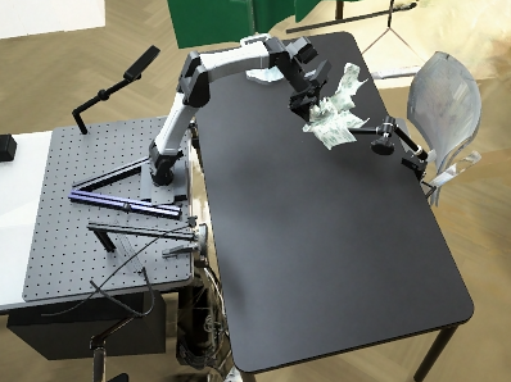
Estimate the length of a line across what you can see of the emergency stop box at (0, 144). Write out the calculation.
Real size ~ 9.4 cm
Endpoints: (0, 134), (0, 162)
Size in the image = 162 - 134 = 28 px
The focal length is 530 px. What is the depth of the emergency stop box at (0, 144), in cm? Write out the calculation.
Depth = focal length * real size / size in the image = 530 * 9.4 / 28 = 177.9 cm
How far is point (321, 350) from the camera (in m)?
1.435
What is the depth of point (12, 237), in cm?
162.7
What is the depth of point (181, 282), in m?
1.546
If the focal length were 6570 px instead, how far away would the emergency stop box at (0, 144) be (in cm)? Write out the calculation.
Depth = focal length * real size / size in the image = 6570 * 9.4 / 28 = 2205.6 cm
